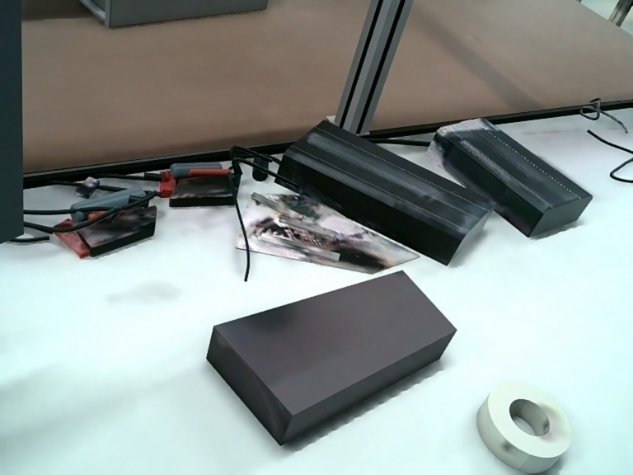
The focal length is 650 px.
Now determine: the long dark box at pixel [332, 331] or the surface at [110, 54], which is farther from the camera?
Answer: The surface at [110, 54]
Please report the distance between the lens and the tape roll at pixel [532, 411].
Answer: Roughly 27.1 inches
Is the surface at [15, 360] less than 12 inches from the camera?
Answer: No
